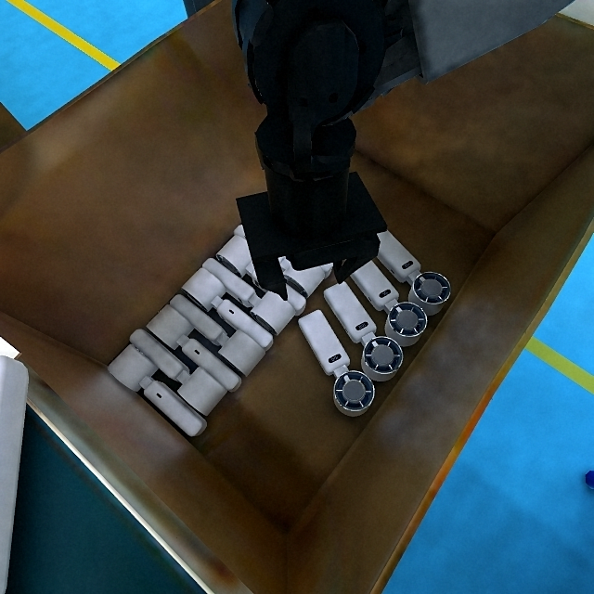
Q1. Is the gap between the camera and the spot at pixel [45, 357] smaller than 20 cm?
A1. No.

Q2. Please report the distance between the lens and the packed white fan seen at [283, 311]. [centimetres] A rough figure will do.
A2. 57

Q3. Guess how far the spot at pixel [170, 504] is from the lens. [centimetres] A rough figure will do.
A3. 31

